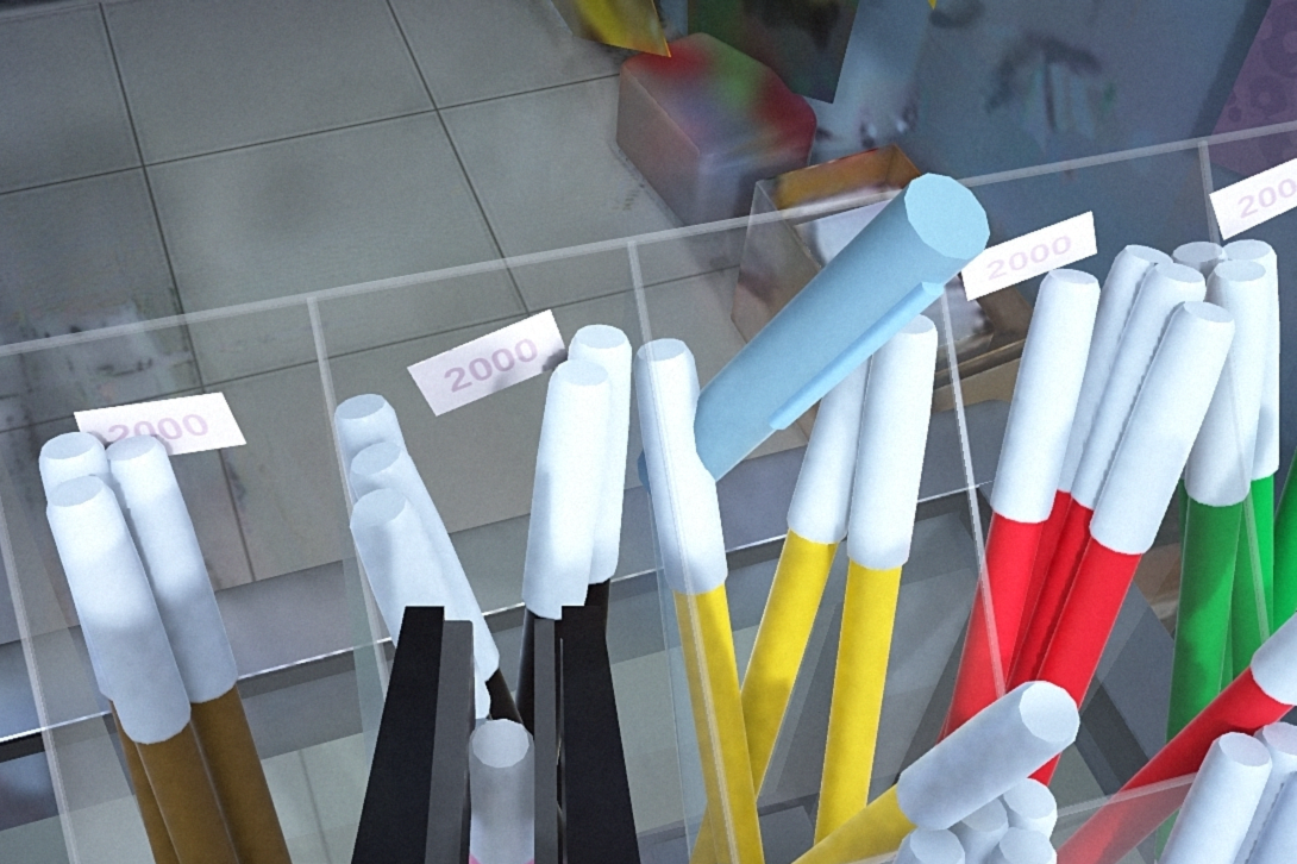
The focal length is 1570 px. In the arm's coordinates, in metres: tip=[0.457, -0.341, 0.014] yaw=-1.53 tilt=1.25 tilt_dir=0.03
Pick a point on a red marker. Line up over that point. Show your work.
Red marker: at (1010, 496)
Where the gripper would land: (501, 747)
Gap right in the image ≈ 0.081 m
Gap up in the image ≈ 0.066 m
Image right, in the arm's axes = (cos(yaw), sin(yaw)) = (cos(-1.53), sin(-1.53)) = (0.041, -0.999)
Image up, in the arm's axes = (-sin(yaw), cos(yaw)) = (0.999, 0.041)
Move = gap right × image right + gap up × image up = 0.081 × (0.041, -0.999) + 0.066 × (0.999, 0.041) = (0.069, -0.078) m
Target = tip + move = (0.457, -0.341) + (0.069, -0.078) = (0.526, -0.419) m
Distance to move = √(0.069² + (-0.078)²) = 0.104 m
Lined up to begin with (within 0.02 m)? 0.104 ≥ 0.02, so no
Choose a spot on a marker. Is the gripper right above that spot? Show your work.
Marker: at (1204, 818)
Where the gripper would land: (501, 747)
Gap right in the image ≈ 0.104 m
Gap up in the image ≈ 0.017 m (measured parallel to the ground, though from here the point appears below the landing spot)
Image right, in the arm's axes = (cos(yaw), sin(yaw)) = (cos(-1.53), sin(-1.53)) = (0.041, -0.999)
Image up, in the arm's axes = (-sin(yaw), cos(yaw)) = (0.999, 0.041)
Move = gap right × image right + gap up × image up = 0.104 × (0.041, -0.999) + 0.017 × (0.999, 0.041) = (0.021, -0.103) m
Target = tip + move = (0.457, -0.341) + (0.021, -0.103) = (0.478, -0.444) m
Distance to move = √(0.021² + (-0.103)²) = 0.105 m
Lined up (within 0.02 m)? 0.105 ≥ 0.02, so no
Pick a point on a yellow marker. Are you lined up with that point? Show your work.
Yellow marker: at (1039, 718)
Where the gripper would land: (501, 747)
Gap right in the image ≈ 0.061 m
Gap up in the image ≈ 0.003 m
Image right, in the arm's axes = (cos(yaw), sin(yaw)) = (cos(-1.53), sin(-1.53)) = (0.041, -0.999)
Image up, in the arm's axes = (-sin(yaw), cos(yaw)) = (0.999, 0.041)
Move = gap right × image right + gap up × image up = 0.061 × (0.041, -0.999) + 0.003 × (0.999, 0.041) = (0.005, -0.061) m
Target = tip + move = (0.457, -0.341) + (0.005, -0.061) = (0.462, -0.402) m
Distance to move = √(0.005² + (-0.061)²) = 0.061 m
Lined up (within 0.02 m)? 0.061 ≥ 0.02, so no
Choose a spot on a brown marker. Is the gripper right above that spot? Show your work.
Brown marker: at (102, 590)
Where the gripper would land: (501, 747)
Gap right in the image ≈ -0.053 m
Gap up in the image ≈ 0.028 m
Image right, in the arm's axes = (cos(yaw), sin(yaw)) = (cos(-1.53), sin(-1.53)) = (0.041, -0.999)
Image up, in the arm's axes = (-sin(yaw), cos(yaw)) = (0.999, 0.041)
Move = gap right × image right + gap up × image up = -0.053 × (0.041, -0.999) + 0.028 × (0.999, 0.041) = (0.026, 0.054) m
Target = tip + move = (0.457, -0.341) + (0.026, 0.054) = (0.483, -0.287) m
Distance to move = √(0.026² + 0.054²) = 0.060 m
Lined up (within 0.02 m)? 0.060 ≥ 0.02, so no
